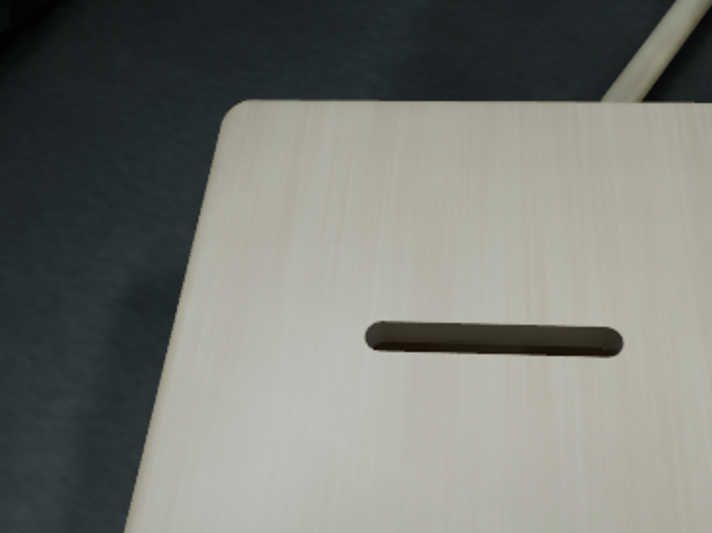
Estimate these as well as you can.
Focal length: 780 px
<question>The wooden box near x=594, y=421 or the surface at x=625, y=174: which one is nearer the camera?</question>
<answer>The wooden box near x=594, y=421.</answer>
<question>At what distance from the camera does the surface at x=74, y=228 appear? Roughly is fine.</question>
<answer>35 cm.</answer>
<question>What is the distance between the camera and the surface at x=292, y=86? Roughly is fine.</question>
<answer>38 cm.</answer>
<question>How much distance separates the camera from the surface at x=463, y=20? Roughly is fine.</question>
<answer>40 cm.</answer>
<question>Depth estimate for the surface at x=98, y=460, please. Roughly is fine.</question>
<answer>29 cm.</answer>
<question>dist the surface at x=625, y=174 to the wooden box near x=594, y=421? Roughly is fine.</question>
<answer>7 cm.</answer>
